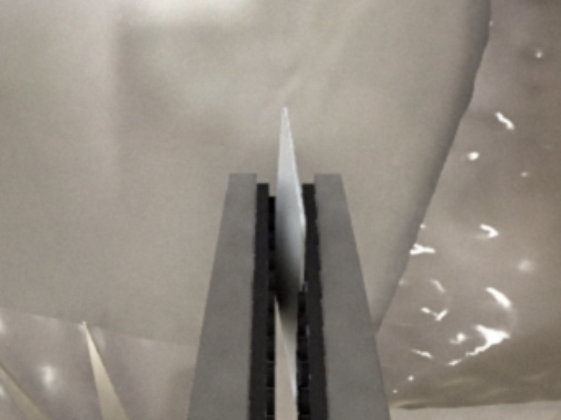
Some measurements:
Operator: Less than 0.3 m from the camera: is that where the point at (412, 304) is? Reply YES or NO.
Robot: YES
Operator: Which has the lower depth value, the point at (285, 324) or the point at (362, 178)?
Robot: point at (285, 324)
Operator: How far away does the point at (221, 285) sit from the point where this was shot? Give it in m. Digits only.
Robot: 0.085
